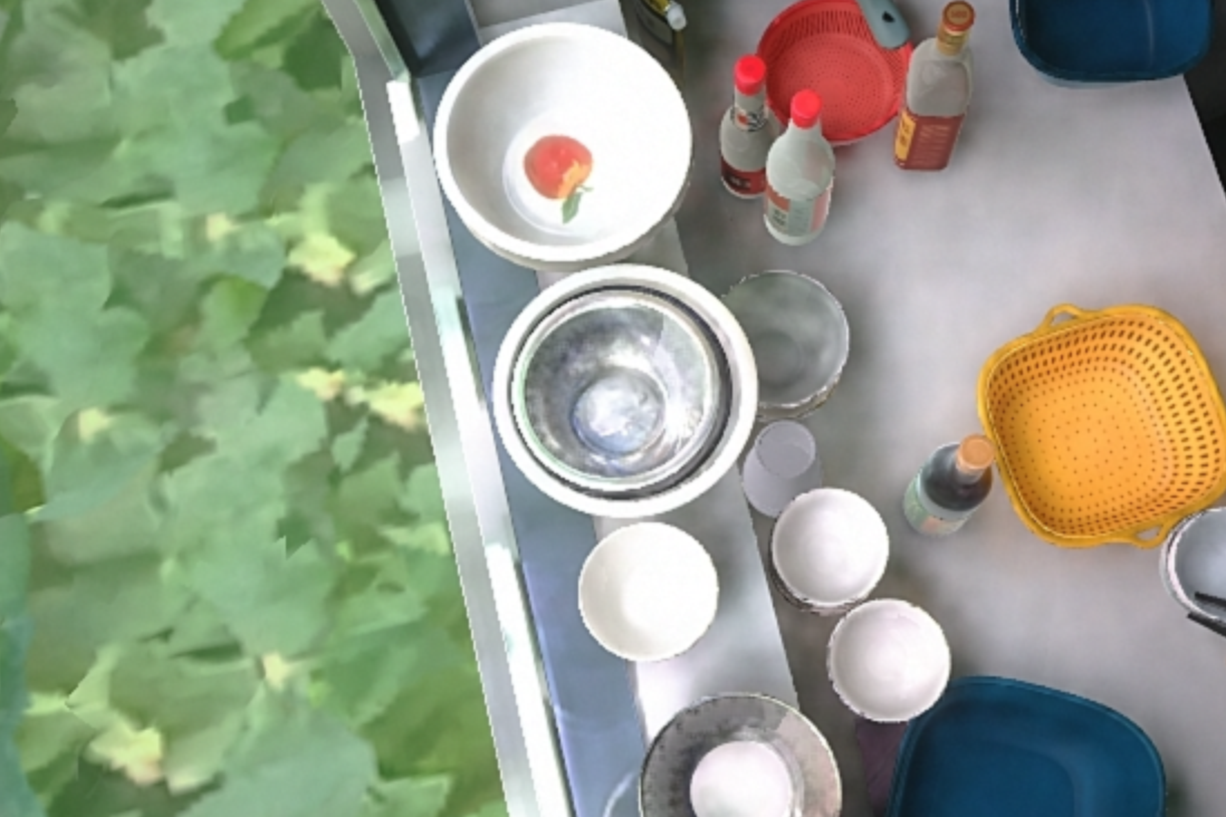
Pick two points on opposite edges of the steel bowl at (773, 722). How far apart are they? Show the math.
Physical size ~ 16.8 cm
Endpoints: (639, 795), (841, 795)
Apparent size = 841 - 639 = 202 px
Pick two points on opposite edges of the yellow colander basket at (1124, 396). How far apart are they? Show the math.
Physical size ~ 23.5 cm
Endpoints: (998, 469), (1216, 382)
Apparent size = sqrt((1216 - 998)**2 + (469 - 382)**2) = 235 px
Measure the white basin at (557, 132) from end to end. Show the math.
Physical size ~ 22.7 cm
Endpoints: (433, 141), (692, 141)
Apparent size = 692 - 433 = 259 px
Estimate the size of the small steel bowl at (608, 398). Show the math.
Physical size ~ 17.8 cm
Endpoints: (514, 390), (720, 390)
Apparent size = 720 - 514 = 206 px
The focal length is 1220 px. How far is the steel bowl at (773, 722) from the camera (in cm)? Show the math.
Distance = focal length * physical size / apparent size = 1220 * 16.8 / 202 = 101.5 cm
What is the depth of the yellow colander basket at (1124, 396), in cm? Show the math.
Distance = focal length * physical size / apparent size = 1220 * 23.5 / 235 = 122.0 cm
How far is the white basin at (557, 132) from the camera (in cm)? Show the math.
Distance = focal length * physical size / apparent size = 1220 * 22.7 / 259 = 106.9 cm
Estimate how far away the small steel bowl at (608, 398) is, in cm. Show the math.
Distance = focal length * physical size / apparent size = 1220 * 17.8 / 206 = 105.4 cm
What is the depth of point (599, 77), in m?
1.132
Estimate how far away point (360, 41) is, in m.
1.191
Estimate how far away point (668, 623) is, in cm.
107.2
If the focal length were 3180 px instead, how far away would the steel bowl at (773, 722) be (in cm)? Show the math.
Distance = focal length * physical size / apparent size = 3180 * 16.8 / 202 = 264.5 cm
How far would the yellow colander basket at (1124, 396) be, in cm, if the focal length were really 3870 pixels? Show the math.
Distance = focal length * physical size / apparent size = 3870 * 23.5 / 235 = 387.0 cm
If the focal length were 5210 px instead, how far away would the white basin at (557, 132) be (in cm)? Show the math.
Distance = focal length * physical size / apparent size = 5210 * 22.7 / 259 = 456.6 cm
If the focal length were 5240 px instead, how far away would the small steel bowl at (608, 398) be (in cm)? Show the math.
Distance = focal length * physical size / apparent size = 5240 * 17.8 / 206 = 452.8 cm
